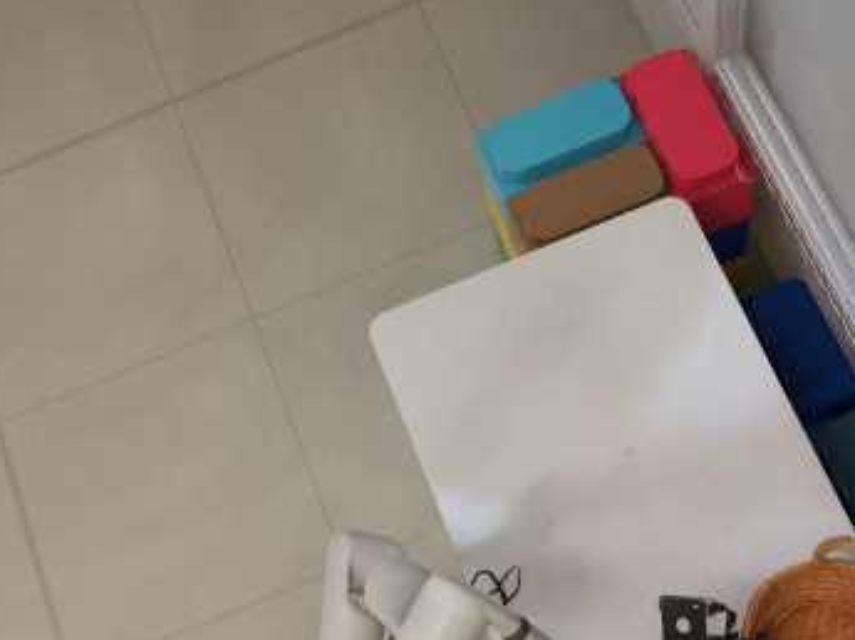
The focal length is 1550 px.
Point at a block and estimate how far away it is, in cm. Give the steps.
Position in the image: (667, 115)
Opposite edges: (650, 57), (733, 222)
Span in pixels = sqrt((733 - 650)^2 + (222 - 57)^2) = 185 px
True span: about 33.9 cm
Depth = focal length * true span / span in pixels = 1550 * 33.9 / 185 = 284.0 cm
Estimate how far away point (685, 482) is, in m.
2.490
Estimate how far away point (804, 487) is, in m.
2.455
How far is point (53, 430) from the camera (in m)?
3.347
